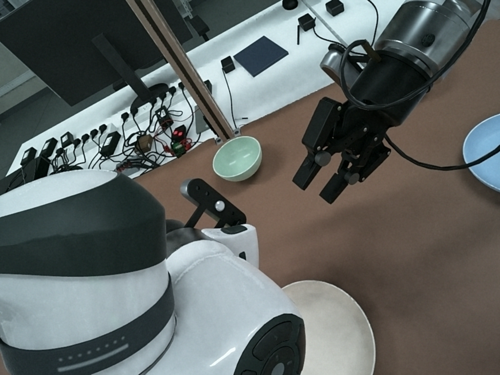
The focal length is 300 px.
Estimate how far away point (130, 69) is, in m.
1.185
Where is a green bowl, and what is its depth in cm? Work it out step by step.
Position in the image: (247, 156)
Edges: (221, 176), (257, 140)
Apparent span = sqrt((257 - 221)**2 + (176 - 140)**2) = 51 px
True span ~ 13.4 cm
Depth = focal length * true span / apparent span = 300 * 13.4 / 51 = 78.8 cm
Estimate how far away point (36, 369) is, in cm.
14.9
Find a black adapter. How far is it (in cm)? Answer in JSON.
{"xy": [330, 7], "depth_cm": 107.6}
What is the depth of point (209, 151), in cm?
91.2
